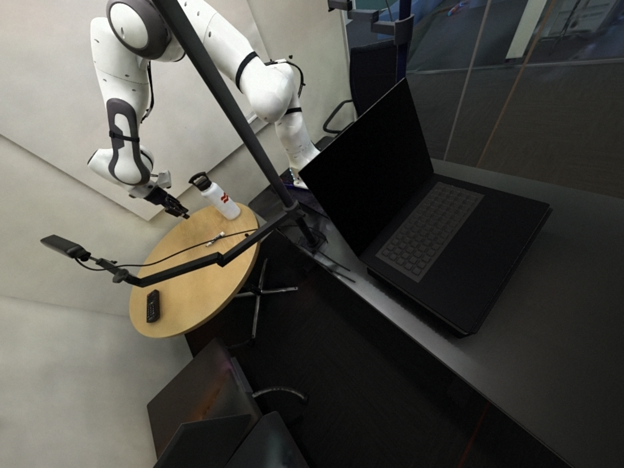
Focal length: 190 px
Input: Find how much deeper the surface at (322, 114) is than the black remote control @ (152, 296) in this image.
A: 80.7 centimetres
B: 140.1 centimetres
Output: A
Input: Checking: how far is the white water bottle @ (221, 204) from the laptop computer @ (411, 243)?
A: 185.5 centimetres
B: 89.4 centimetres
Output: B
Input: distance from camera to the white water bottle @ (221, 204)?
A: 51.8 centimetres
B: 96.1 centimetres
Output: B
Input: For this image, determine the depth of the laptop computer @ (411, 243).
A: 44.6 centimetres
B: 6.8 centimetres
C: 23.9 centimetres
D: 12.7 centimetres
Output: A
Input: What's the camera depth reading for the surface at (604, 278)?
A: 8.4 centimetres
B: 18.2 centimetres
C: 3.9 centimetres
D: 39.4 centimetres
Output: D
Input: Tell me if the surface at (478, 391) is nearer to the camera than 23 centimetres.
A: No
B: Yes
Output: A
